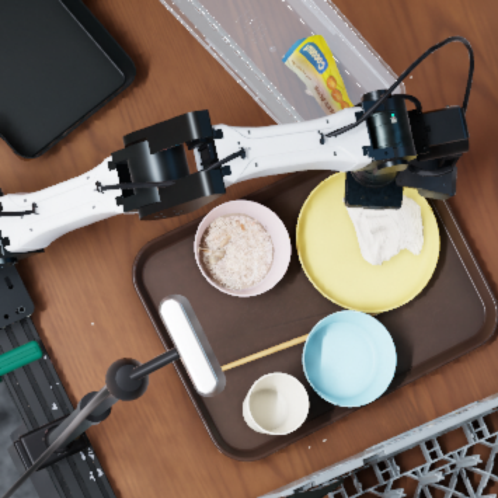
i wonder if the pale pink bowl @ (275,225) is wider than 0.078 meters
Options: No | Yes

Yes

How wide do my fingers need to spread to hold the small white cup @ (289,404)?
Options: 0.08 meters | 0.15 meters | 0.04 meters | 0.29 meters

0.08 meters

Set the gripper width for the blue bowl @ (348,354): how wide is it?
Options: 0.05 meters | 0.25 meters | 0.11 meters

0.11 meters

